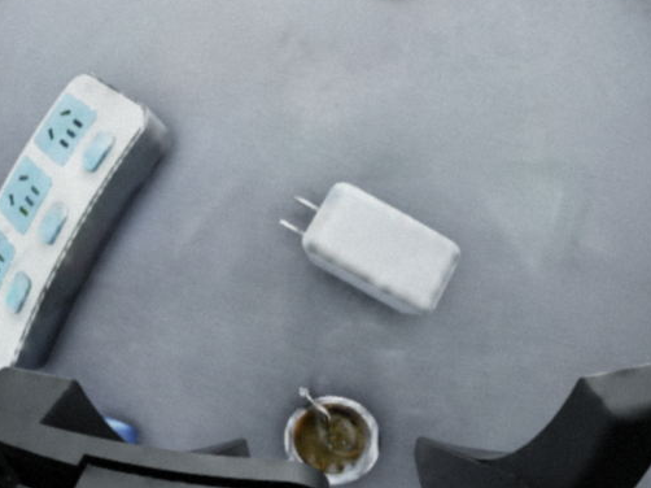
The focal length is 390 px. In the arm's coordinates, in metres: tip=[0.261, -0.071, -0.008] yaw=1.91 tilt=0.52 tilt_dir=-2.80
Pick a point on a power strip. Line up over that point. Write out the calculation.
Power strip: pixel (48, 238)
Where the gripper would land: (331, 437)
Offset right in the image ≈ -0.138 m
Offset up in the image ≈ 0.089 m
Image right, in the arm's axes = (cos(yaw), sin(yaw)) = (cos(1.91), sin(1.91)) = (-0.333, 0.943)
Image up, in the arm's axes = (-sin(yaw), cos(yaw)) = (-0.943, -0.333)
Move = offset right × image right + offset up × image up = -0.138 × (-0.333, 0.943) + 0.089 × (-0.943, -0.333) = (-0.038, -0.160) m
New position = tip + move = (0.261, -0.071) + (-0.038, -0.160) = (0.223, -0.231) m
Distance to move = √((-0.038)² + (-0.160)²) = 0.164 m
Lined up to begin with (within 0.02 m)? 0.164 ≥ 0.02, so no
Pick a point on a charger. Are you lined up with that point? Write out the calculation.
Charger: pixel (416, 260)
Where the gripper would land: (331, 437)
Offset right in the image ≈ 0.031 m
Offset up in the image ≈ 0.076 m
Image right, in the arm's axes = (cos(yaw), sin(yaw)) = (cos(1.91), sin(1.91)) = (-0.333, 0.943)
Image up, in the arm's axes = (-sin(yaw), cos(yaw)) = (-0.943, -0.333)
Move = offset right × image right + offset up × image up = 0.031 × (-0.333, 0.943) + 0.076 × (-0.943, -0.333) = (-0.082, 0.004) m
New position = tip + move = (0.261, -0.071) + (-0.082, 0.004) = (0.179, -0.067) m
Distance to move = √((-0.082)² + 0.004²) = 0.082 m
Lined up (within 0.02 m)? 0.082 ≥ 0.02, so no
